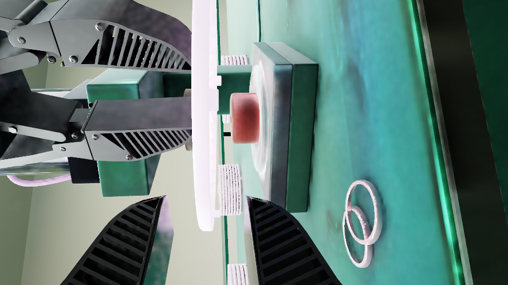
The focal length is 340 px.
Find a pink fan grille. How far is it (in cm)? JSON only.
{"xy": [205, 177], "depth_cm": 11.6}
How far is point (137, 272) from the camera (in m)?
0.093
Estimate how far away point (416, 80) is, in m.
0.132
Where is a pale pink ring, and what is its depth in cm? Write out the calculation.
Pixel: (365, 183)
Edge pixels: (364, 179), (364, 244)
Apparent span = 244 - 179 = 65 px
True span: about 3.1 cm
Distance = focal length * true span / apparent span = 340 * 3.1 / 65 = 16.2 cm
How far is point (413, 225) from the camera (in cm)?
13.6
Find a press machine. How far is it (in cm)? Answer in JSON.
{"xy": [280, 133], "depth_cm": 26.0}
